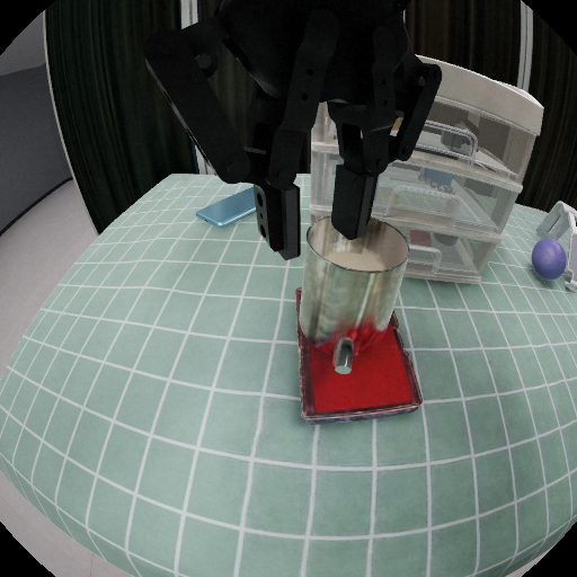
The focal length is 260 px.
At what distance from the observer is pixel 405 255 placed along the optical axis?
148mm

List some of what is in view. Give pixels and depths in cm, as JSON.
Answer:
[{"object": "purple ball", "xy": [550, 266], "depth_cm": 22.1}, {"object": "metal pitcher", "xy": [333, 265], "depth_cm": 13.1}, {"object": "blue smartphone", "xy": [222, 213], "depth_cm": 35.2}]

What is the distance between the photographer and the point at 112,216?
73.1cm

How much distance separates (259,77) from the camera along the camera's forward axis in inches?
2.71

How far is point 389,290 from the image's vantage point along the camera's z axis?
138mm

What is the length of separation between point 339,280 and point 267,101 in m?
0.09

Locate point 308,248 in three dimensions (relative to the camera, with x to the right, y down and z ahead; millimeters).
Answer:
(11, -23, 146)

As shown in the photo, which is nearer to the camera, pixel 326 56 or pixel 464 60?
pixel 326 56

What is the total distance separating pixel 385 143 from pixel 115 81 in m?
0.73

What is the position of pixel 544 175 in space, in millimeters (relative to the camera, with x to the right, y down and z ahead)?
(915, -404, 512)

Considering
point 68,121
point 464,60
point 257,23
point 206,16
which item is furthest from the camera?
point 68,121

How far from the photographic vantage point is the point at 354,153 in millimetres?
109

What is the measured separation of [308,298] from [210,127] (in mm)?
119

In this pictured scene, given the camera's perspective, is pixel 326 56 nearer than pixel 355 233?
Yes

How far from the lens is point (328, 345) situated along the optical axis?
6.79 inches

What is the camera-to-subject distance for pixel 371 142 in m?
0.09

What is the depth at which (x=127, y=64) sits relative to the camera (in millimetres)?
356

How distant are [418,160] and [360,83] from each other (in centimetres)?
12.8
